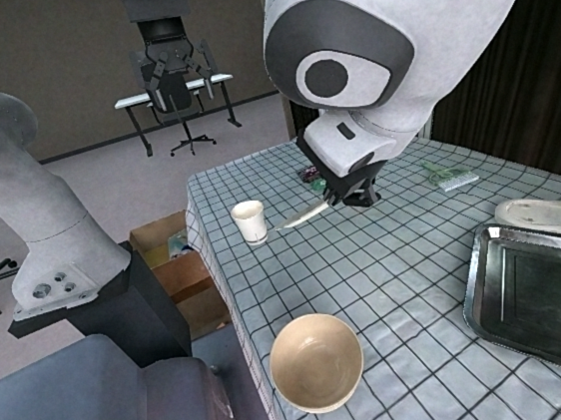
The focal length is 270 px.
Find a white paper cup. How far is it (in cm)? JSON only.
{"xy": [252, 229], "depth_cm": 58.7}
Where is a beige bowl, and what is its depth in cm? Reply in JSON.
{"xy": [327, 378], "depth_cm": 35.4}
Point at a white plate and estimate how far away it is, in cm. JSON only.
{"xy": [321, 206], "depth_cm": 46.3}
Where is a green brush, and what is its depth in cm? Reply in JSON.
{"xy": [464, 178], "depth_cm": 66.6}
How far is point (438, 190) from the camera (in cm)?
66.0
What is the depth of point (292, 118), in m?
1.805
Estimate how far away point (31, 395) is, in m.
0.398
